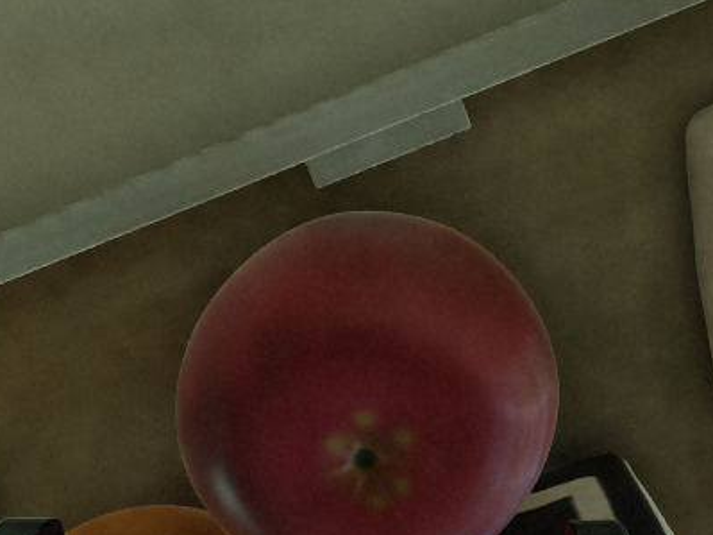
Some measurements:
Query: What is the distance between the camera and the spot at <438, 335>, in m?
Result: 0.148 m.
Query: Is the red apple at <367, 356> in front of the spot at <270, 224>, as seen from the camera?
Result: Yes.
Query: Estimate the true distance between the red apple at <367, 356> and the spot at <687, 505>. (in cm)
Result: Somewhere around 12.8 cm.
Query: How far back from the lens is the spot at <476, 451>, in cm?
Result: Its depth is about 15.1 cm.
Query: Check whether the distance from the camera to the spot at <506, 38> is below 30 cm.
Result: Yes.
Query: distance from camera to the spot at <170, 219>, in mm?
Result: 219 mm.
